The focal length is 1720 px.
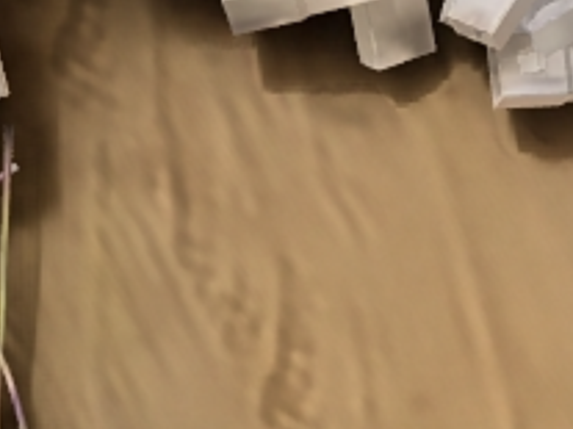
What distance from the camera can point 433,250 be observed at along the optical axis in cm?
32.9

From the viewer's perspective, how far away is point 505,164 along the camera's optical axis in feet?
1.093

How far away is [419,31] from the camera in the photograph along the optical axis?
1.073 ft

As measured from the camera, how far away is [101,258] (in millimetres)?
324

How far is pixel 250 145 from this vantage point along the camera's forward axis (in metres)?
0.330

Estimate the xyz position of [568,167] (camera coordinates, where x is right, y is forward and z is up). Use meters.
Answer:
(0.055, 0.334, 0.009)

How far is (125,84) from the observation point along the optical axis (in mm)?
331

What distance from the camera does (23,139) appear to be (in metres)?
0.328

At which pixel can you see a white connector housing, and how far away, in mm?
(269, 4), 317 mm

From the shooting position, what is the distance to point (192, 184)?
32.8cm
